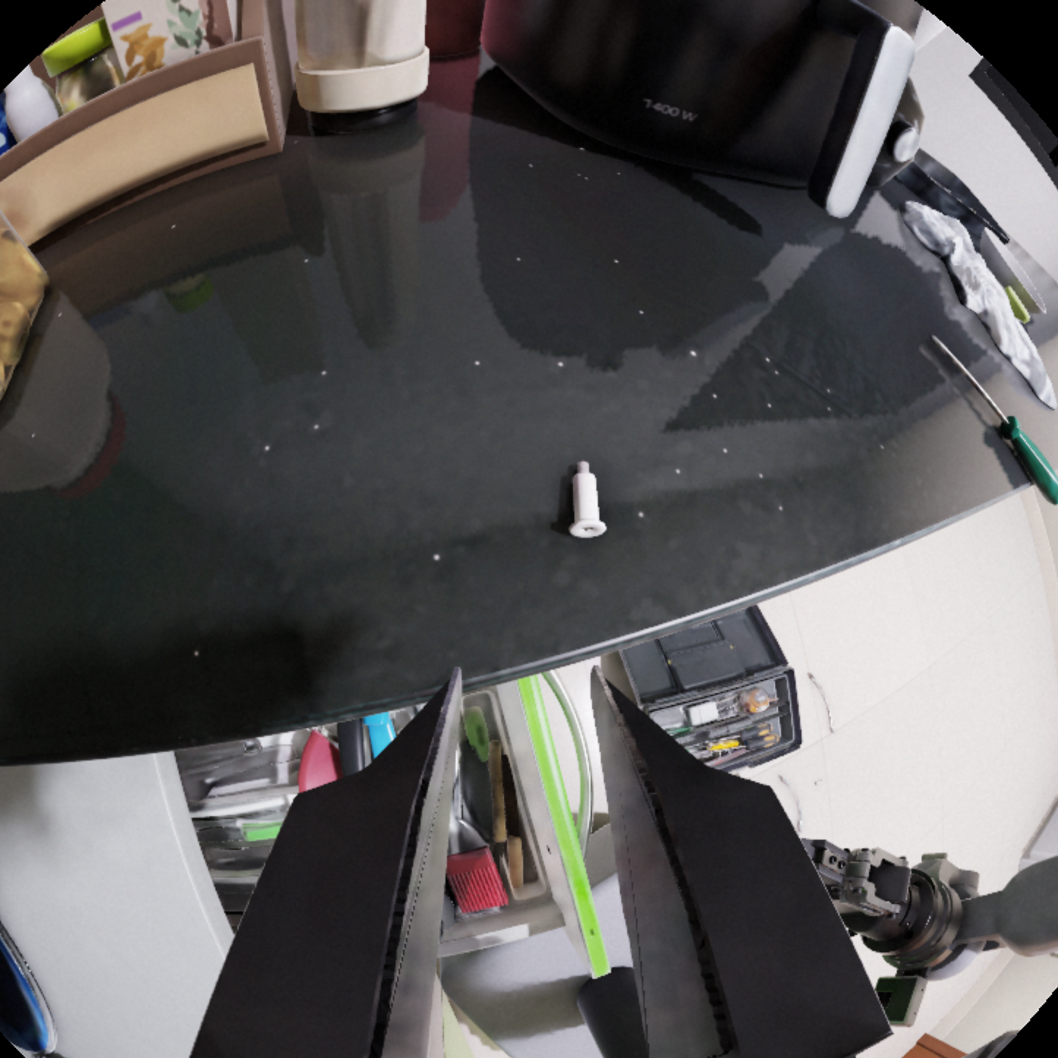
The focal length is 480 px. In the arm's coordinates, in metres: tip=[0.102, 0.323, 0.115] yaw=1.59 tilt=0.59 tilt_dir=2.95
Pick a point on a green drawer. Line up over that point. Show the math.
Green drawer: at (567, 907)
Spot straight below the gripper: (488, 675)
Offset right in the image ≈ 0.075 m
Offset up in the image ≈ -0.180 m
Image right, in the arm's axes = (cos(yaw), sin(yaw)) = (cos(1.59), sin(1.59)) = (-0.019, 1.000)
Image up, in the arm's axes = (-sin(yaw), cos(yaw)) = (-1.000, -0.019)
Move = offset right × image right + offset up × image up = 0.075 × (-0.019, 1.000) + (-0.180) × (-1.000, -0.019) = (0.179, 0.078) m
Target = tip + move = (0.102, 0.323) + (0.179, 0.078) = (0.281, 0.401) m
Length of the move = √(0.179² + 0.078²) = 0.195 m
Lined up to begin with (within 0.02 m)? 0.195 ≥ 0.02, so no
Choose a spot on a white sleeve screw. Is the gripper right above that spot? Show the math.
White sleeve screw: at (585, 493)
Spot straight below the gripper: (488, 675)
Offset right in the image ≈ 0.028 m
Offset up in the image ≈ 0.052 m
Image right, in the arm's axes = (cos(yaw), sin(yaw)) = (cos(1.59), sin(1.59)) = (-0.019, 1.000)
Image up, in the arm's axes = (-sin(yaw), cos(yaw)) = (-1.000, -0.019)
Move = offset right × image right + offset up × image up = 0.028 × (-0.019, 1.000) + 0.052 × (-1.000, -0.019) = (-0.053, 0.027) m
Target = tip + move = (0.102, 0.323) + (-0.053, 0.027) = (0.049, 0.350) m
Length of the move = √((-0.053)² + 0.027²) = 0.059 m
Lined up (within 0.02 m)? 0.059 ≥ 0.02, so no
